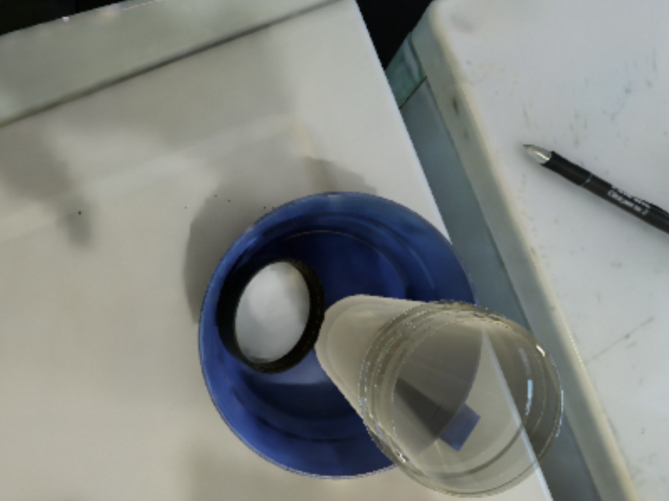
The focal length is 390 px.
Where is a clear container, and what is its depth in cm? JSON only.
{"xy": [464, 375], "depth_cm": 13.4}
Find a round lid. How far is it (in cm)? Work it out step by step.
Location: (274, 305)
Opposite edges: (252, 367), (289, 257)
Apparent span = √((289 - 252)² + (367 - 257)²) = 116 px
Actual span ≈ 4.8 cm
Depth = focal length × actual span / apparent span = 390 × 4.8 / 116 = 16.1 cm
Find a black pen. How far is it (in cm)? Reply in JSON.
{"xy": [560, 165], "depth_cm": 27.4}
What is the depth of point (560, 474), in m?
0.375
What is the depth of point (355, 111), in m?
0.192
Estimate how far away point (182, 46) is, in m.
0.186
